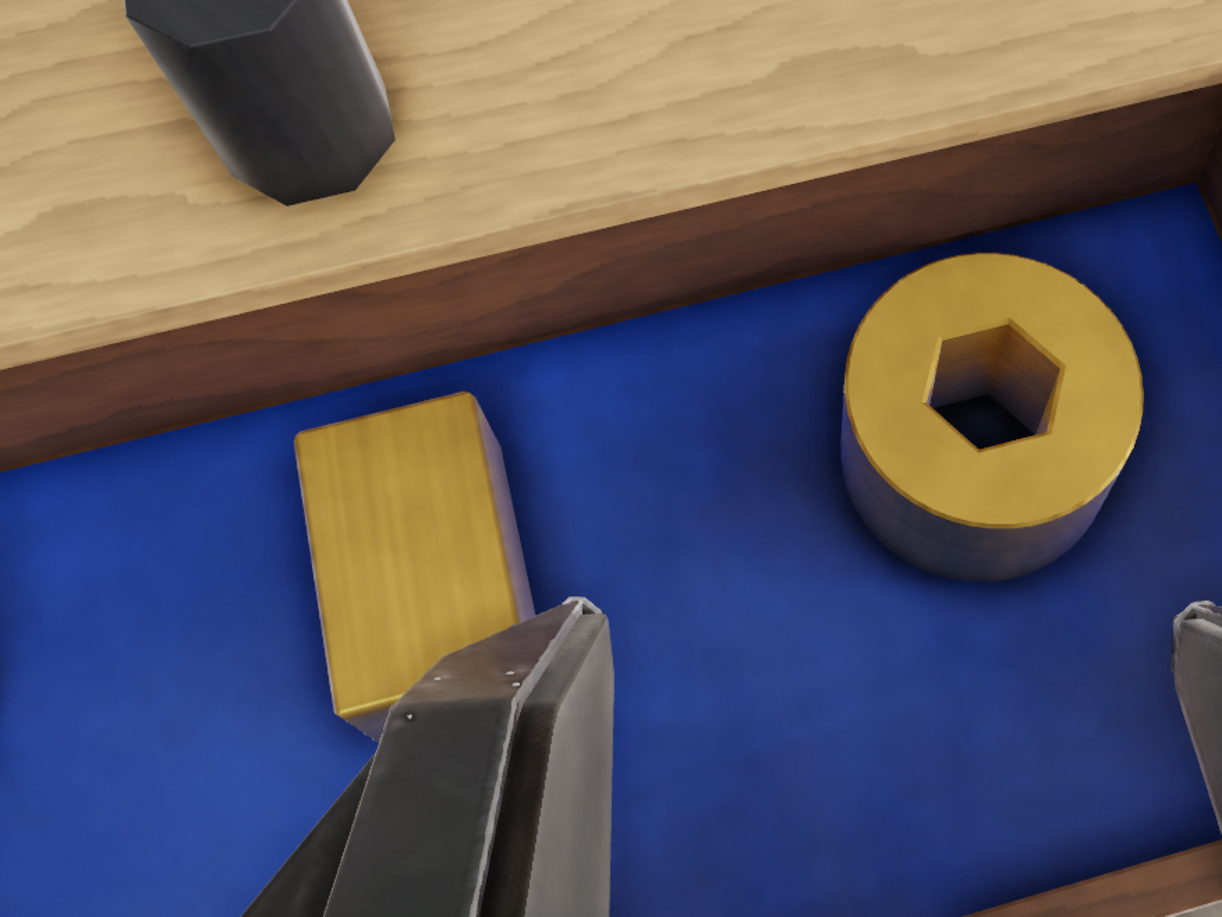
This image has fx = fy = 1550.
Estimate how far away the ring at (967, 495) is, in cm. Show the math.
True size ≈ 3.0 cm
Edges: (903, 558), (1058, 269)
Size in pixels = √((1058 - 903)² + (558 - 269)²) = 328 px
Distance from the camera = focal length · true size / size in pixels = 1550 · 3.0 / 328 = 14.2 cm
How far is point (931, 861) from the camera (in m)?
0.135
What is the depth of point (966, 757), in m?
0.138
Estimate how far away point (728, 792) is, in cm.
13.7
